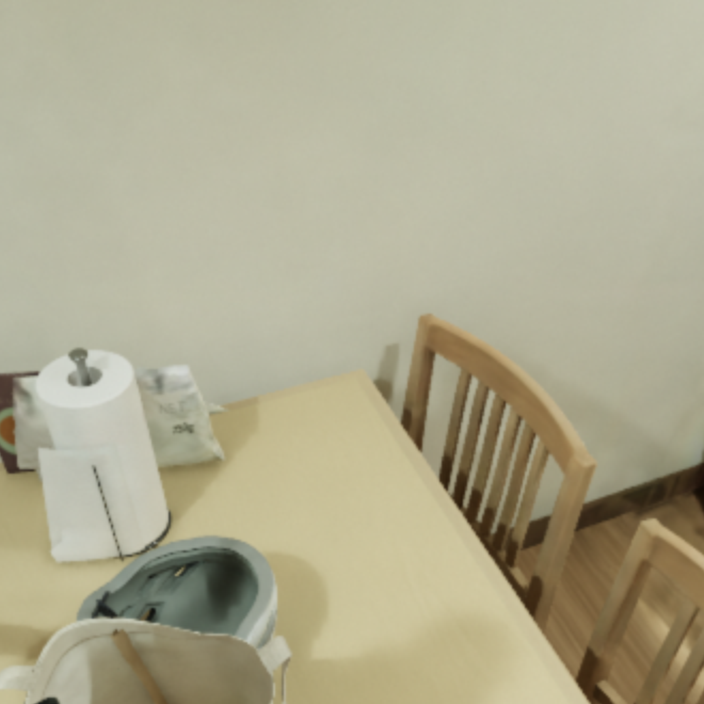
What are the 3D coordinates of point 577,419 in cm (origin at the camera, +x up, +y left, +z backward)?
(-16.0, -53.6, -213.7)

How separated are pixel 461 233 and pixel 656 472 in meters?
1.059

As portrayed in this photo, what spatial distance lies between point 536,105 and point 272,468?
76.5 cm

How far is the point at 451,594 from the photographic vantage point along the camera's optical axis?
51.43 inches

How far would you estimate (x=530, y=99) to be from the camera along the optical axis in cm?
160.4

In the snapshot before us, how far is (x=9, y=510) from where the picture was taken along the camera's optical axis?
1480 millimetres

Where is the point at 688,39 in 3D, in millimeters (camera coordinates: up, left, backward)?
(559, -606, -1645)

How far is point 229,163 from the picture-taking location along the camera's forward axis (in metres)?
1.489

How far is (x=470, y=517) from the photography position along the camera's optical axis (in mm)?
1732

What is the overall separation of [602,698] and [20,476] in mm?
994

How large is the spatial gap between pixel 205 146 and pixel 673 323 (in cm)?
114.8

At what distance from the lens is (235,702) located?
1.030m

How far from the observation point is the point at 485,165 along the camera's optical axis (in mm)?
1648

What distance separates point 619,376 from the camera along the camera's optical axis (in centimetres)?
210.5
